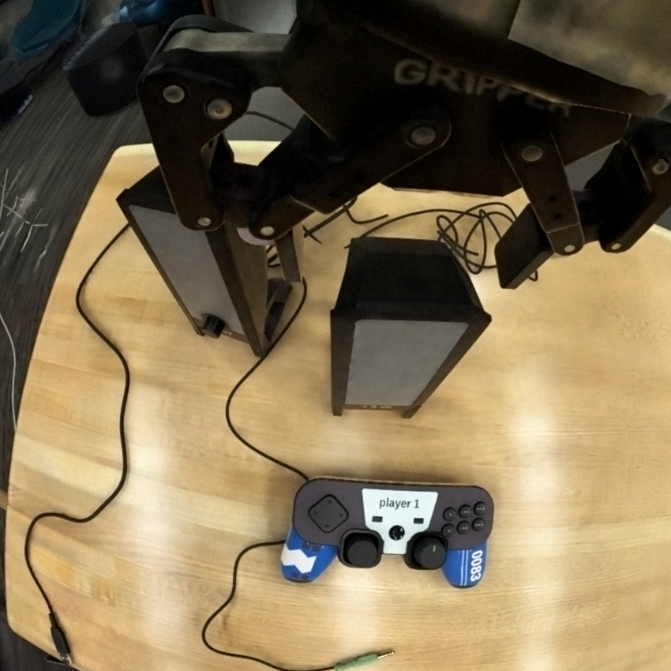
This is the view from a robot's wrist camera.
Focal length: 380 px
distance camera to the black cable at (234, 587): 242 mm
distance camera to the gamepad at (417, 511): 229 mm
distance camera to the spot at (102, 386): 293 mm
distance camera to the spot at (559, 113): 61 mm
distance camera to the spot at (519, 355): 304 mm
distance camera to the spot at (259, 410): 290 mm
